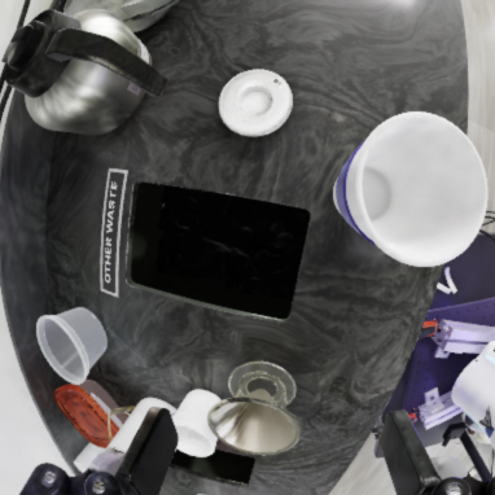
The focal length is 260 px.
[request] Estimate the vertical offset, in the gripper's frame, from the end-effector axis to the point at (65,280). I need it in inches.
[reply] For the arm to point straight at the point at (65,280), its up/down shift in gripper coordinates is 1.0in down.
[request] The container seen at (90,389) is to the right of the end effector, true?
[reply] no
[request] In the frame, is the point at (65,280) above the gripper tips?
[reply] Yes.
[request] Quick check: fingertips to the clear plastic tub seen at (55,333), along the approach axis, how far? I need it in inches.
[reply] Around 7.2in forward.
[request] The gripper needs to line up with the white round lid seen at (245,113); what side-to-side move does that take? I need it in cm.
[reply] 4.0cm to the left to line up with the white round lid seen at (245,113).
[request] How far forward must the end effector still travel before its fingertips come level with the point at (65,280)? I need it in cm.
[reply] Approximately 22.5cm.
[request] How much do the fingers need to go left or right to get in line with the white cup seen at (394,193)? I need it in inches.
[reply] 4.7in to the right, approximately.
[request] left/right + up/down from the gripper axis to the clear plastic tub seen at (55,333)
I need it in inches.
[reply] The alignment correction needed for the clear plastic tub seen at (55,333) in the gripper's own frame is 14.9in to the left and 4.2in down.
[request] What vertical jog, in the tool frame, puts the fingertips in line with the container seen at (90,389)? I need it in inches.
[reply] The up/down offset of the container seen at (90,389) from the tool axis, in the gripper frame, is 8.6in down.
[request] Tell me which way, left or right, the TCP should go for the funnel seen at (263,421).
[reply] Hmm, left.
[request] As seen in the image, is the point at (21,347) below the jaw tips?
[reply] No.
